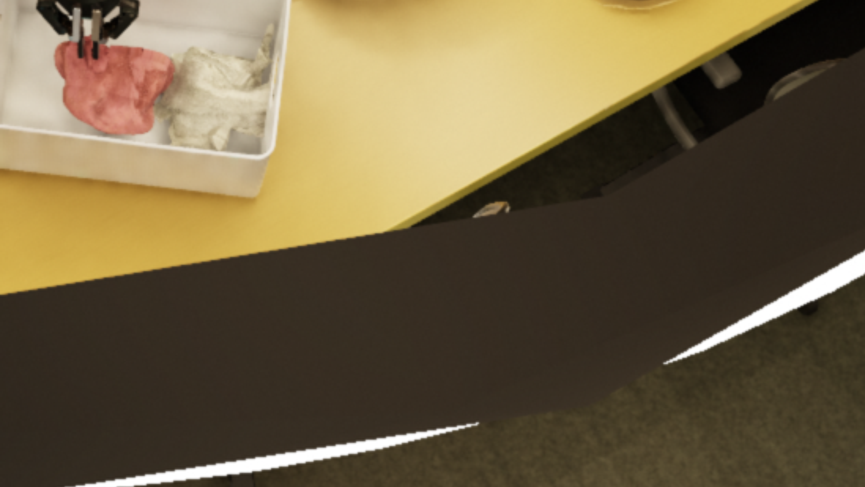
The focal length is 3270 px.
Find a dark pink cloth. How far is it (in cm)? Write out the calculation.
Pixel: (114, 95)
Endpoints: (97, 130), (118, 45)
Size in the image = sqrt((118 - 97)**2 + (130 - 45)**2) = 88 px
Real size ~ 11.8 cm
Distance = focal length * real size / size in the image = 3270 * 11.8 / 88 = 438.5 cm
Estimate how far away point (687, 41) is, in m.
4.569
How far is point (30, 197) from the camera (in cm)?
432.1
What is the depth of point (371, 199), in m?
4.390
